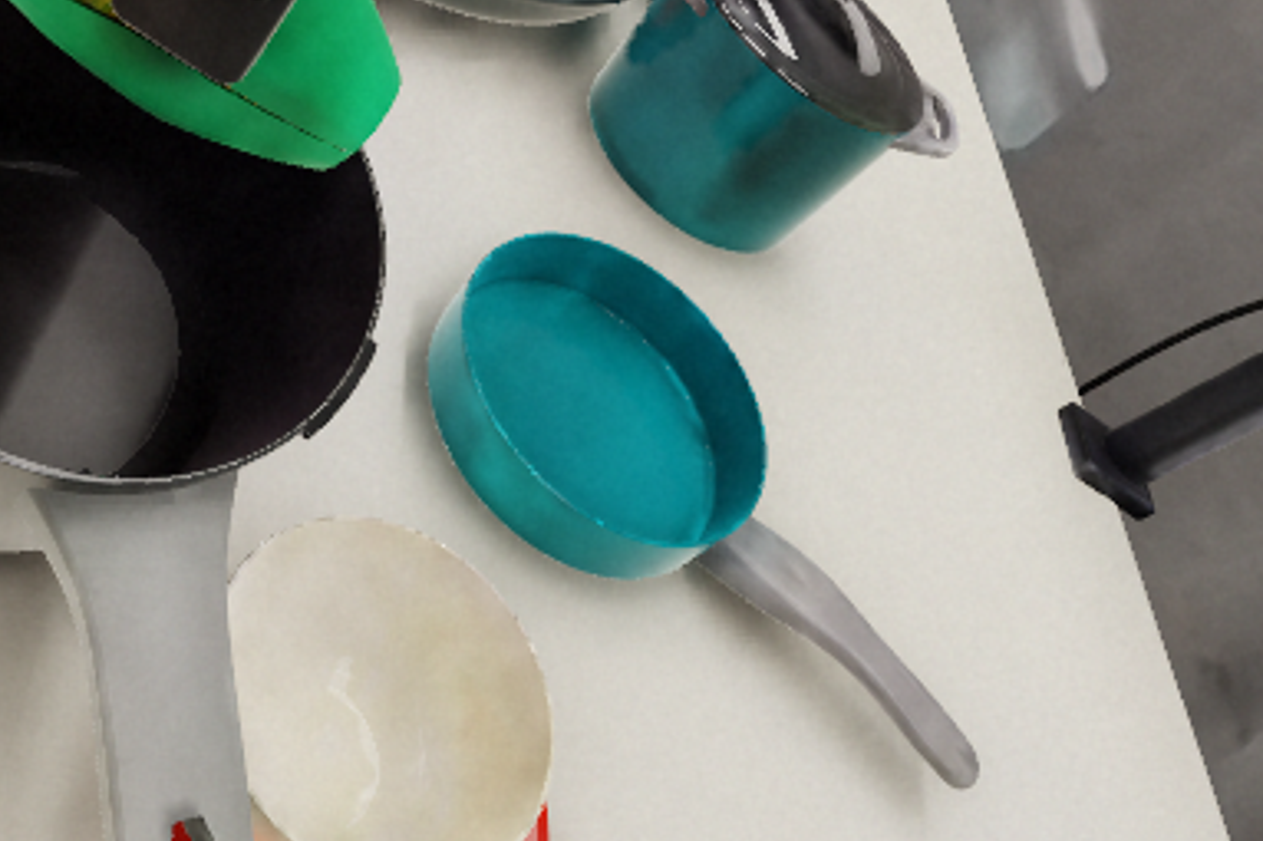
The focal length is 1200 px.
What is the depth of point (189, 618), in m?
0.212
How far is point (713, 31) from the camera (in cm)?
44.0
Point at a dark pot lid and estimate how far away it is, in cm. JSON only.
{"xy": [812, 24], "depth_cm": 45.4}
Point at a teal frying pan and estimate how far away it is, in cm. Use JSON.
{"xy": [595, 413], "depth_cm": 39.0}
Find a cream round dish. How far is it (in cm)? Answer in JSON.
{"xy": [450, 707], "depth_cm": 27.9}
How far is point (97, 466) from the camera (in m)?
0.287
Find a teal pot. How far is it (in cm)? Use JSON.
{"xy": [753, 153], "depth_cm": 45.1}
